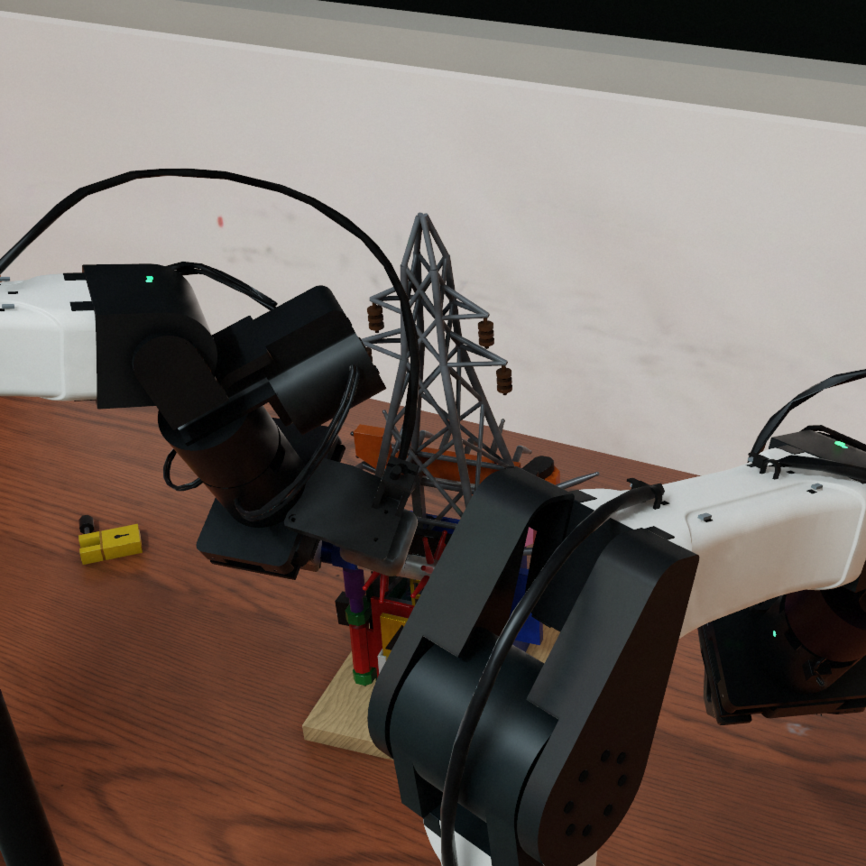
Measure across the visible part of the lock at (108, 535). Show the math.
Actual span ≈ 5.6 cm
Edges: (79, 540), (139, 531)
Apparent span = √((139 - 79)² + (540 - 531)²) = 61 px
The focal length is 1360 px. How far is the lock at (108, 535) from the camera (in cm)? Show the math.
Distance from the camera = focal length × actual span / apparent span = 1360 × 5.6 / 61 = 124.9 cm
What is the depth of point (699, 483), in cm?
58.6
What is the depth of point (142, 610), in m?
1.228
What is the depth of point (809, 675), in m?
0.759
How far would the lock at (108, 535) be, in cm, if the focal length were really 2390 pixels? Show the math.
Distance from the camera = focal length × actual span / apparent span = 2390 × 5.6 / 61 = 219.4 cm
